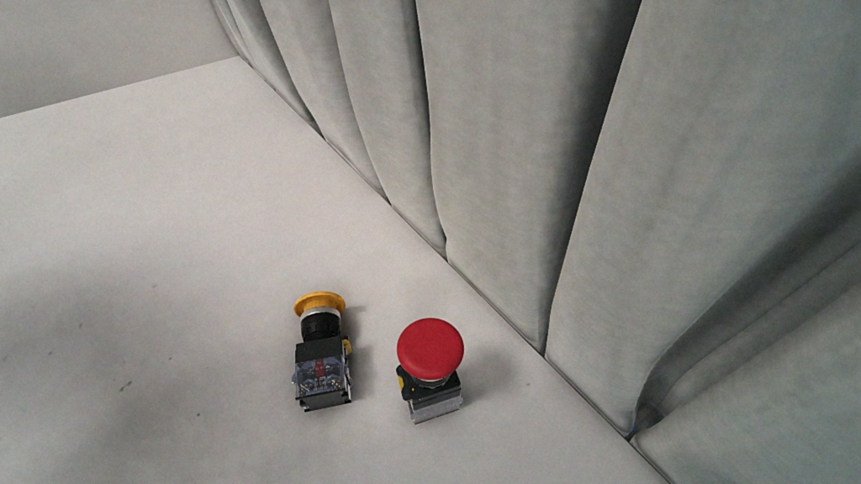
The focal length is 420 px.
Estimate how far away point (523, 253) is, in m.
0.23
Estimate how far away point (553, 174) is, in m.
0.19
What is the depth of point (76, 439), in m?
0.27
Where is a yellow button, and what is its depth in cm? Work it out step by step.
Pixel: (314, 370)
Endpoints: (322, 290), (322, 408)
Size in pixels = 408 − 290 = 118 px
Actual size ≈ 8.0 cm
Distance = focal length × actual size ÷ size in pixels = 420 × 8.0 ÷ 118 = 28.5 cm
